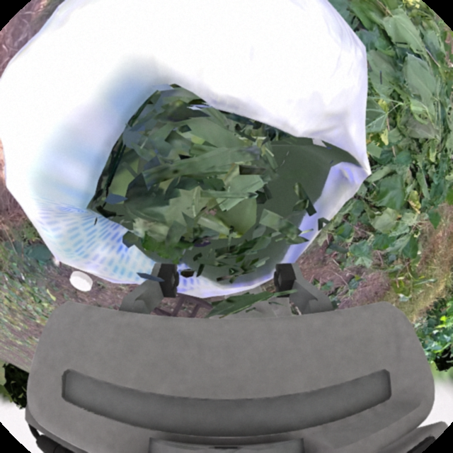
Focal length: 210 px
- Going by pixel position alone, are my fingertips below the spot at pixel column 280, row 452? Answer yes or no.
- no
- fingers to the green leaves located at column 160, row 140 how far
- 4.2 in
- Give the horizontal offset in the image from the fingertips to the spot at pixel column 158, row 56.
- left: 1.6 in
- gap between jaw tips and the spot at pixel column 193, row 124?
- 4.0 in
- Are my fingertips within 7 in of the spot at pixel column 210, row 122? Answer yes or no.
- yes
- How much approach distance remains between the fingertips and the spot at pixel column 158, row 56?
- 1.1 in
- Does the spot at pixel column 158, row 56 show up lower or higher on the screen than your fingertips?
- higher
